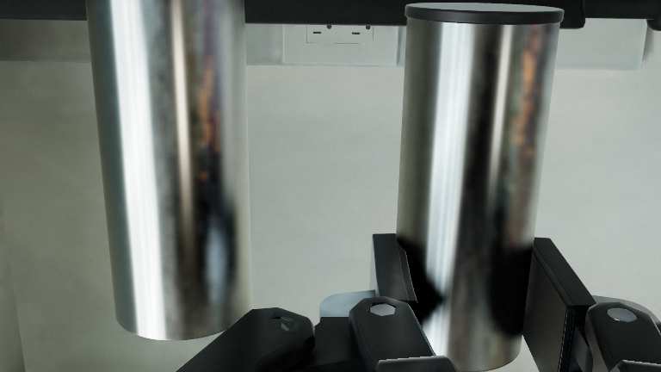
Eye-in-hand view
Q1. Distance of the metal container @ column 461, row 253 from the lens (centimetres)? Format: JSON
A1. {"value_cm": 14.5}

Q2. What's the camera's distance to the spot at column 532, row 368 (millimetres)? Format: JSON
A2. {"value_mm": 839}

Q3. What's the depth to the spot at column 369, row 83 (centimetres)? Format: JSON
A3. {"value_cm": 73.3}

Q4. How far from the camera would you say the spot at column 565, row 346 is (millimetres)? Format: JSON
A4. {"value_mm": 132}

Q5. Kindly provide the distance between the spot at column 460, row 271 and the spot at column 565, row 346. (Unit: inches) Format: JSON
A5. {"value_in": 1.0}

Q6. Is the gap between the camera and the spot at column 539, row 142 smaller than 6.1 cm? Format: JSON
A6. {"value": false}

